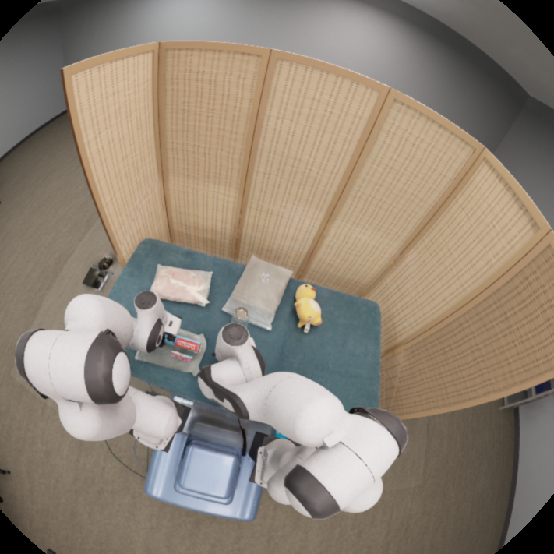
From the viewpoint of this shot, is the point at x=400, y=280 under 300 cm away?
1: Yes
2: No

1

distance from camera to the grey frosted zip bag at x=266, y=284?
1: 191 cm
2: 120 cm
3: 479 cm
4: 302 cm

2

Estimate the distance from the camera to the yellow plush toy at x=312, y=314.
1: 53 cm
2: 107 cm

2

Quick one: the point at x=365, y=106 nearer the lens than the point at x=310, y=337?
1: Yes
2: No

1

